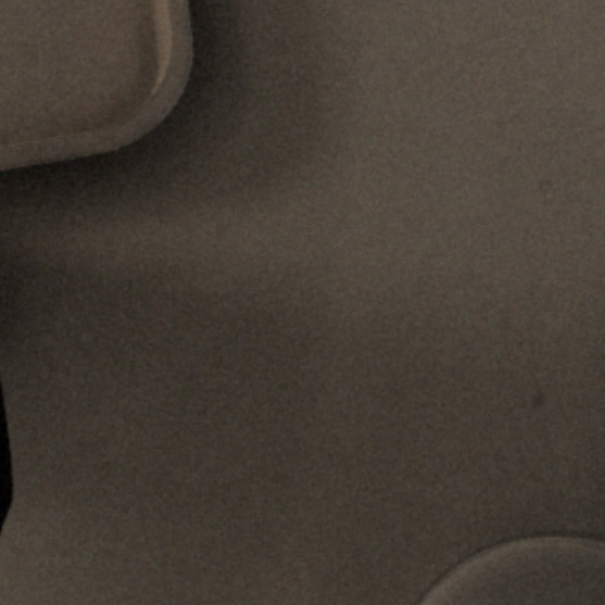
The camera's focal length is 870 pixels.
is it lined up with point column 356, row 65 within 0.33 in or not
Nope
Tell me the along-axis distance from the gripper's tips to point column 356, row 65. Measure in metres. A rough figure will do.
0.17
